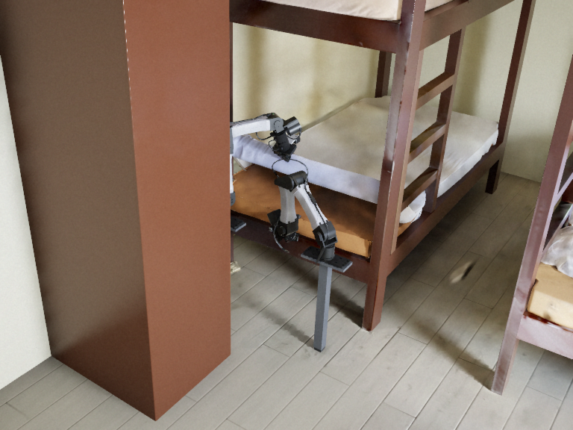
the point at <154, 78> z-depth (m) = 2.14
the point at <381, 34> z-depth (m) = 2.64
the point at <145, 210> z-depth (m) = 2.29
